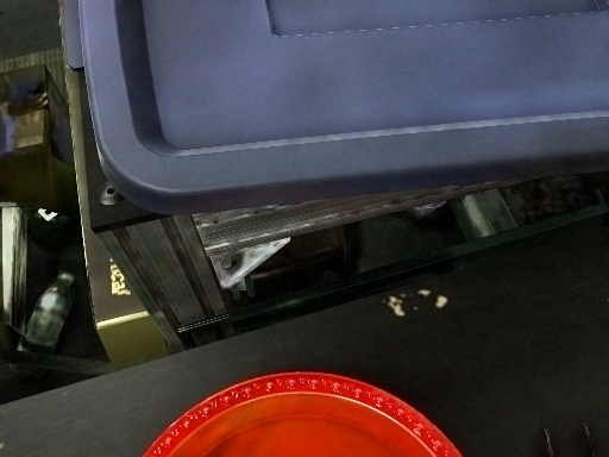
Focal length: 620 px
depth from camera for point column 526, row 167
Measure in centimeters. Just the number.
28.3
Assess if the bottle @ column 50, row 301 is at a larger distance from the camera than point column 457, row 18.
Yes.
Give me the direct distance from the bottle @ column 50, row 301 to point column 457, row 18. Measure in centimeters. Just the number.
101.5
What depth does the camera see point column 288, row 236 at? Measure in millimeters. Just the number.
372
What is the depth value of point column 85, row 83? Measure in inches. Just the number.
14.5
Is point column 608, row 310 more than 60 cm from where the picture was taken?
No.
